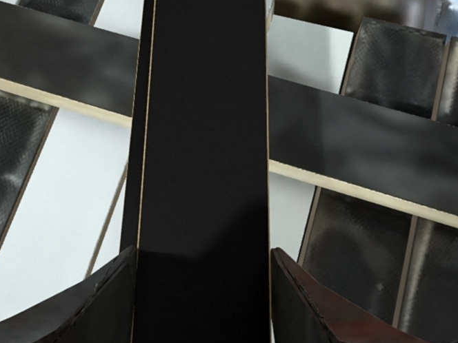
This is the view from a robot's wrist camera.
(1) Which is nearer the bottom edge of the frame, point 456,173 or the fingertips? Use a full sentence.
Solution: The fingertips are closer to the bottom edge than point 456,173.
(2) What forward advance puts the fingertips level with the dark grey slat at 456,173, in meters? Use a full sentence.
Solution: Along the gripper's pointing direction, the dark grey slat at 456,173 lies ahead of the fingertips by 0.057m.
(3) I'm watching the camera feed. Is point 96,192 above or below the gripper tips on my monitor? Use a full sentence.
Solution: In the camera image, point 96,192 is above the gripper tips.
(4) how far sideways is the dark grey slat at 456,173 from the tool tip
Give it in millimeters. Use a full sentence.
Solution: Laterally, the dark grey slat at 456,173 lies away from the gripper tips by 105mm to the right.
